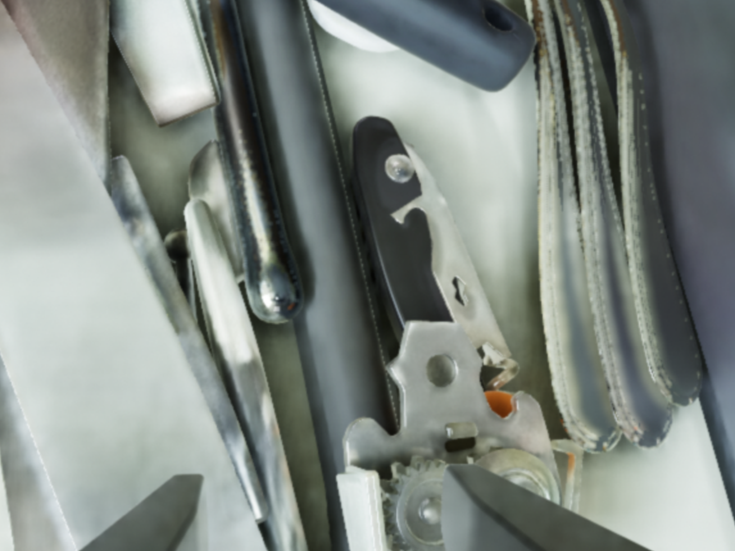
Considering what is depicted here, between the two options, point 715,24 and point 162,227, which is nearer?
point 162,227

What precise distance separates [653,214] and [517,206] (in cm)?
3.6

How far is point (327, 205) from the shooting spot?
0.203m

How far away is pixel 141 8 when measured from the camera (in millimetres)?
193

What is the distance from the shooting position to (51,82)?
0.616ft

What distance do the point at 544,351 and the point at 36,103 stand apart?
0.143 m

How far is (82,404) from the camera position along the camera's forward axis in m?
0.169

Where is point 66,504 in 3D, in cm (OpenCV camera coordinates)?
(-6.4, 4.9, 16.3)

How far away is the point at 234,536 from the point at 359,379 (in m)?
0.047

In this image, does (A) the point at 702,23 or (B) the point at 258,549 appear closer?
(B) the point at 258,549

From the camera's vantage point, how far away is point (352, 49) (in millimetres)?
228

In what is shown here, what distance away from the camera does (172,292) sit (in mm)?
186

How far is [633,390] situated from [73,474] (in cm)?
14.0

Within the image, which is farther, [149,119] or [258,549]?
[149,119]

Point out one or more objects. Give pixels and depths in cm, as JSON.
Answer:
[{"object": "metal cutlery", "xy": [576, 356], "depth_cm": 20.9}, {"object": "utensil", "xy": [150, 7], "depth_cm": 19.3}, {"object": "fork", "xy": [658, 327], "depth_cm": 22.3}, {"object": "utensils", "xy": [136, 427], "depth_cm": 17.2}, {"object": "bottle opener", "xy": [397, 180], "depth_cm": 20.8}]

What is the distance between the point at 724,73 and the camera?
22.3cm

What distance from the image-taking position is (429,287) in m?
0.205

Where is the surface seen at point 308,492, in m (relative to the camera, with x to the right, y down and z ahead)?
(-0.015, 0.054, 0.195)
